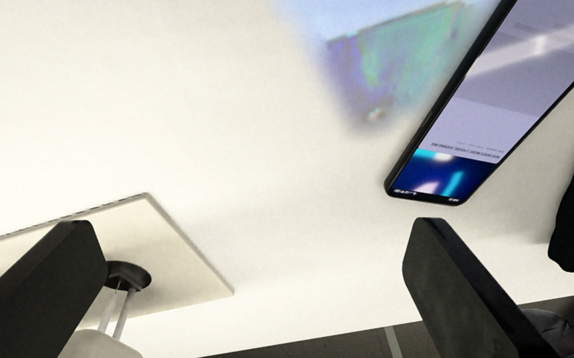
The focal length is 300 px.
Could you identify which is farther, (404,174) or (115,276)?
(115,276)

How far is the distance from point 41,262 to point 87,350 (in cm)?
21.2

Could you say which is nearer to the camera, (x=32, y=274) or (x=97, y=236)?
(x=32, y=274)

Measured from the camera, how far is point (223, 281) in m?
0.332

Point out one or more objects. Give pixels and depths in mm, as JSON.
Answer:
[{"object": "black smartphone", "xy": [567, 20], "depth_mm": 169}]

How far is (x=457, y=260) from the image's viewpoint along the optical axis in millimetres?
63

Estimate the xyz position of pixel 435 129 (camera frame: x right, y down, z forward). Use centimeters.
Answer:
(10.2, -3.4, 20.9)

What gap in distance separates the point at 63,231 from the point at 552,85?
263 mm

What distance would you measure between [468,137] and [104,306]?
0.413 metres

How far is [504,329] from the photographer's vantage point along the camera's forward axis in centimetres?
4.9

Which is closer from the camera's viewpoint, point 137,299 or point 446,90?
point 446,90

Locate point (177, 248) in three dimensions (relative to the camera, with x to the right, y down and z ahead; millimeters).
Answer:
(-106, 67, 281)

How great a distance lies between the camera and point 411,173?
235 millimetres

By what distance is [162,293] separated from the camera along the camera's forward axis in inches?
13.20

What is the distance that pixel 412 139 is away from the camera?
0.220 metres

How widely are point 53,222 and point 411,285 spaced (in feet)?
0.962

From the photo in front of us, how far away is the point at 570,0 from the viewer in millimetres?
162

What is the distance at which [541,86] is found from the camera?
7.64 inches
